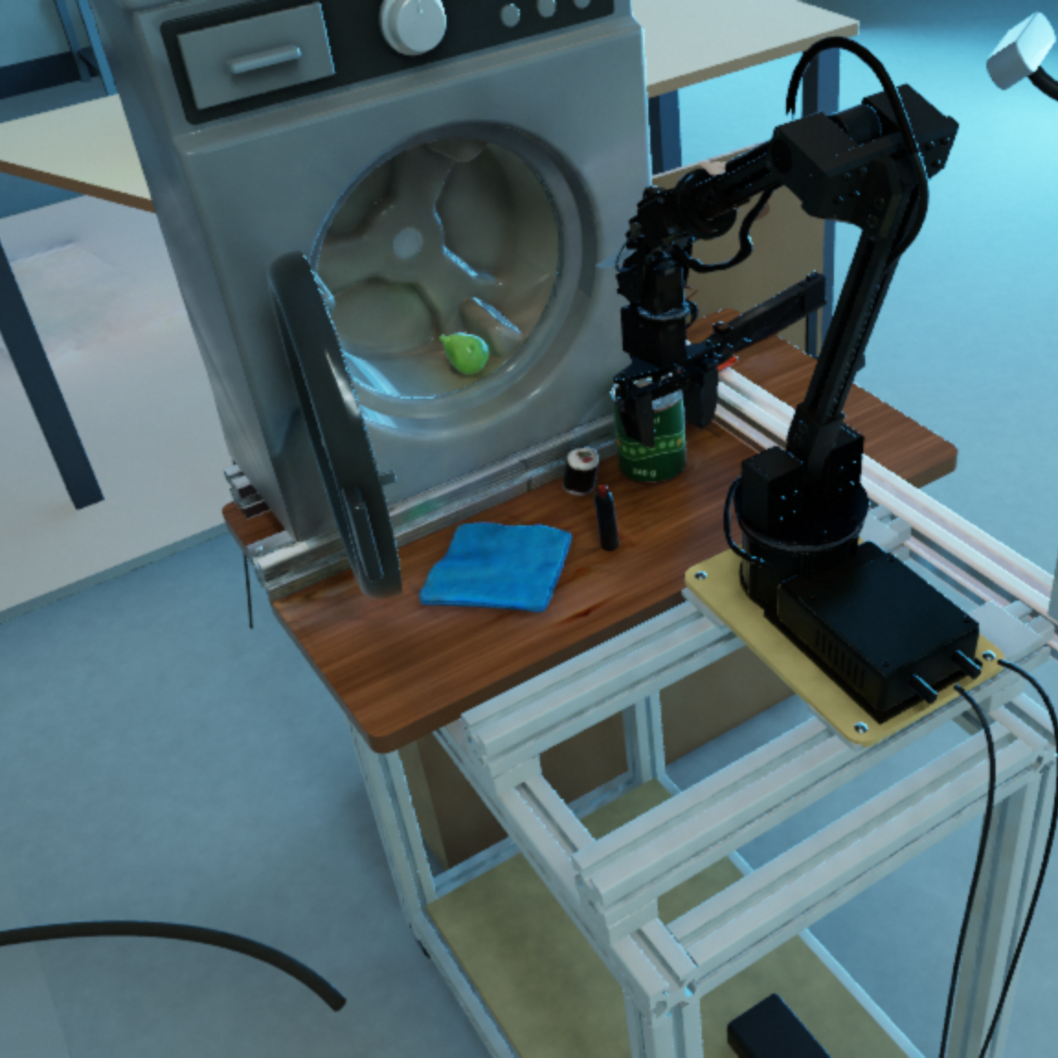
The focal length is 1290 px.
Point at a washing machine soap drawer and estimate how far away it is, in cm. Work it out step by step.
Location: (250, 57)
Edges: (187, 72), (326, 37)
Size in pixels = √((326 - 187)² + (72 - 37)²) = 143 px
Actual size ≈ 10.0 cm
Depth = focal length × actual size / size in pixels = 1290 × 10.0 / 143 = 90.2 cm
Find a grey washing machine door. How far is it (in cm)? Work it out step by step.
Location: (362, 533)
Edges: (284, 253), (397, 594)
Size in pixels = √((397 - 284)² + (594 - 253)²) = 359 px
Actual size ≈ 23.4 cm
Depth = focal length × actual size / size in pixels = 1290 × 23.4 / 359 = 84.1 cm
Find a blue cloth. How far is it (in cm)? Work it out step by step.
Location: (537, 564)
Edges: (437, 562), (561, 570)
Size in pixels = √((561 - 437)² + (570 - 562)²) = 124 px
Actual size ≈ 11.0 cm
Depth = focal length × actual size / size in pixels = 1290 × 11.0 / 124 = 114.4 cm
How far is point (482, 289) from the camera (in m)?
1.205
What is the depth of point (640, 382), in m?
1.192
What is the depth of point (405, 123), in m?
0.961
